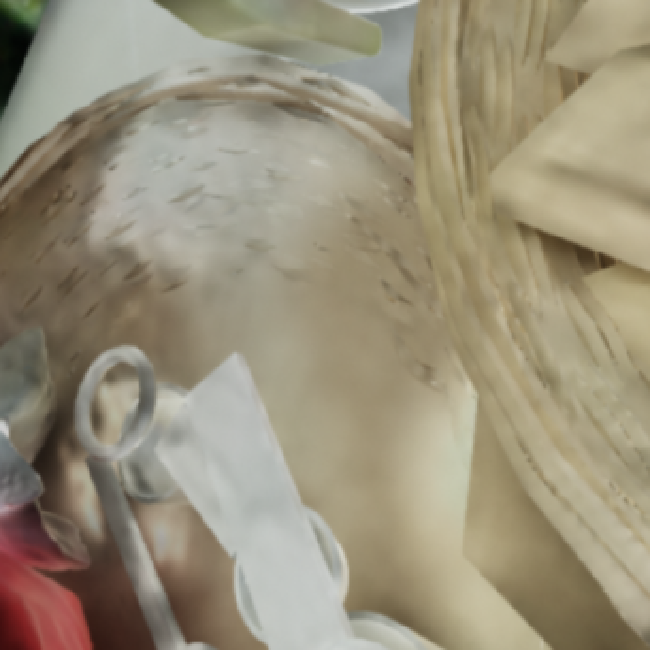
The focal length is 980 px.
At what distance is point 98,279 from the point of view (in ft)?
1.053

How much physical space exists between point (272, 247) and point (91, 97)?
14.2 cm

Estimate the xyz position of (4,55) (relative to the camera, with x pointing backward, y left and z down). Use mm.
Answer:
(-400, 137, -116)

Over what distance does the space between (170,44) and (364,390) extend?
17.0 cm

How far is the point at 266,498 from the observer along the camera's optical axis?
0.202m

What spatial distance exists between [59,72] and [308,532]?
27.3 cm

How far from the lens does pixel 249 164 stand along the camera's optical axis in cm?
27.2

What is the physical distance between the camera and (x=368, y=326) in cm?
25.2

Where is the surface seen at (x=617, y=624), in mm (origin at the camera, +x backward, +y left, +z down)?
(-138, -37, 39)

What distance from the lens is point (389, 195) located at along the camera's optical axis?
231mm

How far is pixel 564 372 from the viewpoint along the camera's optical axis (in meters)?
0.142

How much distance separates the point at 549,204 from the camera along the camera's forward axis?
0.152 meters

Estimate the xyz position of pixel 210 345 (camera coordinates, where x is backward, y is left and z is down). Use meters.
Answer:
(-0.288, 0.034, 0.006)

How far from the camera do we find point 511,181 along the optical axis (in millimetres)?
157

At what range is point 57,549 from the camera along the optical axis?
10.70 inches
